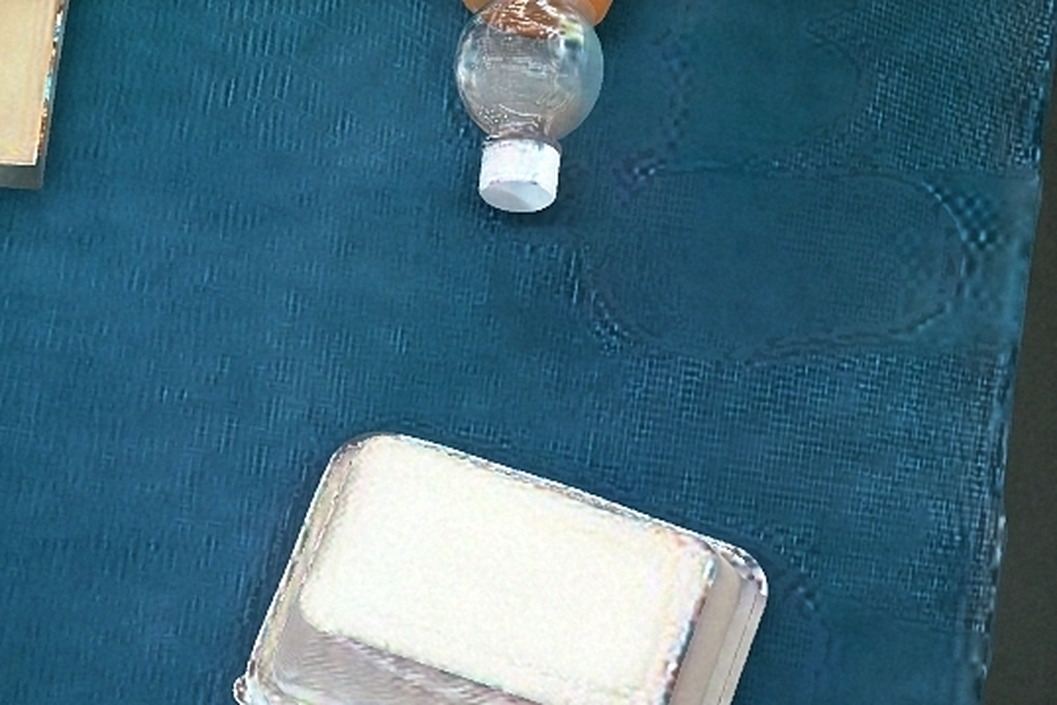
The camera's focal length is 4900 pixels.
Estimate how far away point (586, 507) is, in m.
1.80
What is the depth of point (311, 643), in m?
1.79
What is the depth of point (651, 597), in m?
1.79
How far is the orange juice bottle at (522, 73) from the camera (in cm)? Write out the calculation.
Actual size ≈ 5.8 cm
Edge pixels: (454, 68), (603, 79)
Size in the image = √((603 - 454)² + (79 - 68)²) = 149 px
Depth = focal length × actual size / size in the image = 4900 × 5.8 / 149 = 190.7 cm
